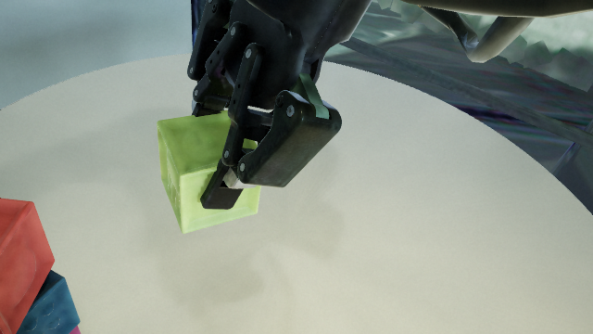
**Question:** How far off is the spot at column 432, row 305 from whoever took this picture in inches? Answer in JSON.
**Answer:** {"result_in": 19.1}

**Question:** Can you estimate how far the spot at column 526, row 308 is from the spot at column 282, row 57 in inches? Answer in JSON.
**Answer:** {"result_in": 17.6}

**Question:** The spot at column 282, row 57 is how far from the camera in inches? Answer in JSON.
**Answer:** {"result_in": 8.5}

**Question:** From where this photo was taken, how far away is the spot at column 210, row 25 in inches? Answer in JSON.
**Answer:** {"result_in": 11.1}

